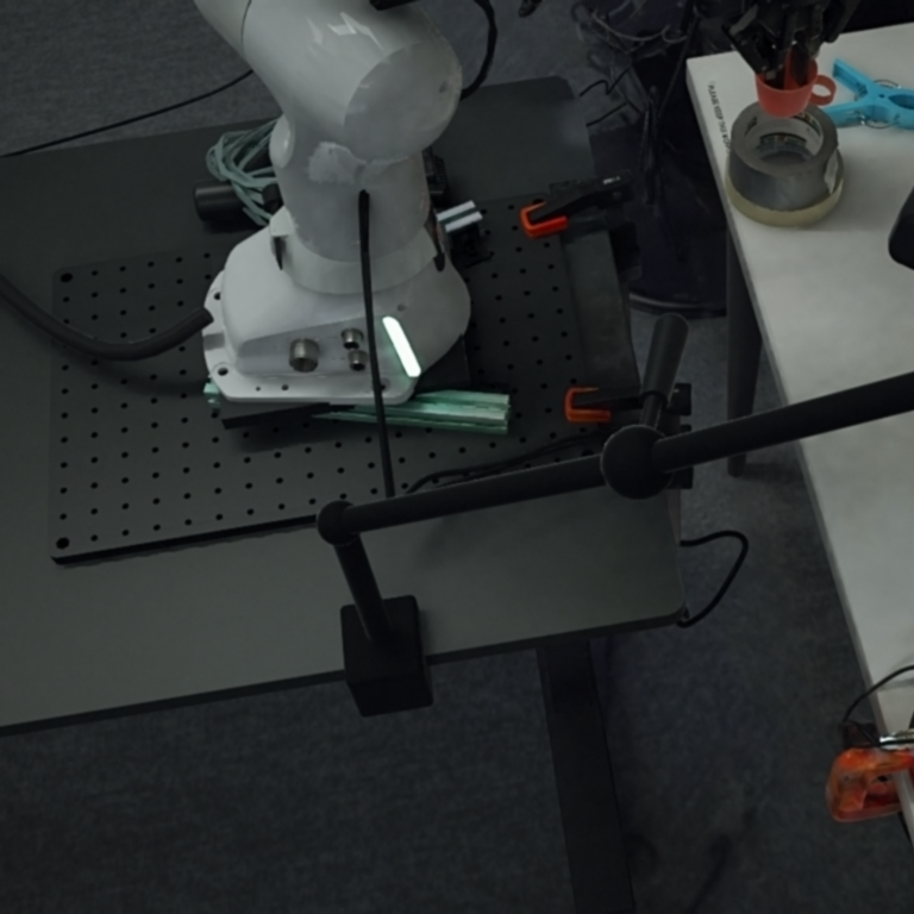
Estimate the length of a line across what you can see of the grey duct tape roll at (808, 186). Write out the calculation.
True span ≈ 10.2 cm
Edge pixels: (729, 155), (836, 155)
Span in pixels = 836 − 729 = 107 px
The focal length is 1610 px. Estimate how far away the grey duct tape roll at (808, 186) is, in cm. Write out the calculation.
Distance from the camera = focal length × true span / span in pixels = 1610 × 10.2 / 107 = 153.5 cm
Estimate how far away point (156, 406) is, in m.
1.37
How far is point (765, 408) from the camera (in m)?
2.34
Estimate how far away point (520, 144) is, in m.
1.53
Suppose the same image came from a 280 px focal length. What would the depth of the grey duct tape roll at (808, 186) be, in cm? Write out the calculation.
Distance from the camera = focal length × true span / span in pixels = 280 × 10.2 / 107 = 26.7 cm
